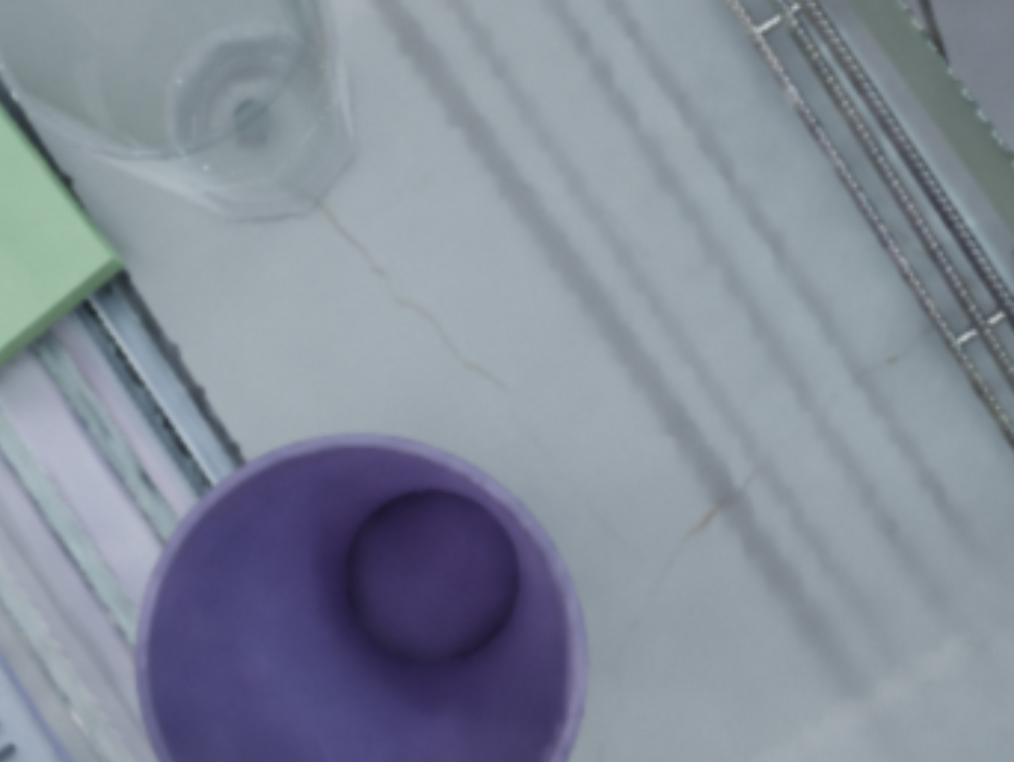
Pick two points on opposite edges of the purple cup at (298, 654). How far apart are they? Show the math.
True span ≈ 8.7 cm
Endpoints: (136, 643), (586, 676)
Span in the image = sqrt((586 - 136)^2 + (676 - 643)^2) = 451 px
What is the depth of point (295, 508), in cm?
21.5
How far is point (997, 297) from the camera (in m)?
0.201
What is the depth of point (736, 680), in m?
0.290
